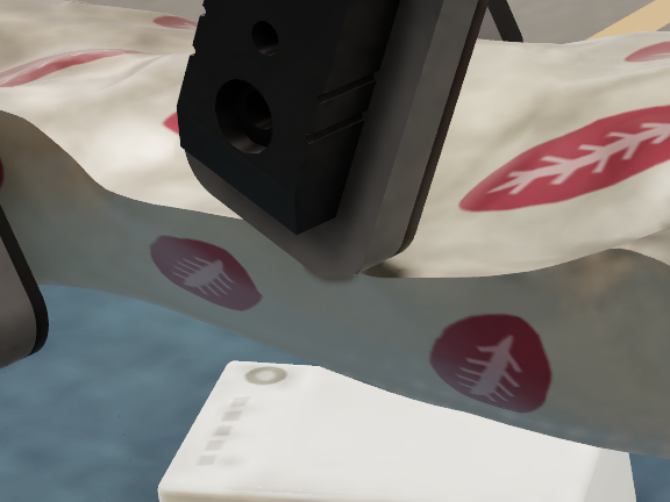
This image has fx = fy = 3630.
Depth comparison of point column 86, row 345 and point column 189, row 145: the farther is point column 86, row 345.
The z-distance from the camera to point column 483, row 490 is 60 centimetres.
From where the picture was taken, point column 220, row 396 is about 64 centimetres away.
The camera sees point column 76, row 121 at a depth of 34 centimetres.
Taking depth into account, point column 357, row 378 and point column 189, row 145 are 5 centimetres apart.
A straight line from point column 220, row 396 to point column 86, row 345 would be 9 centimetres long.
The estimated depth of point column 357, row 378 from the camera is 35 centimetres.
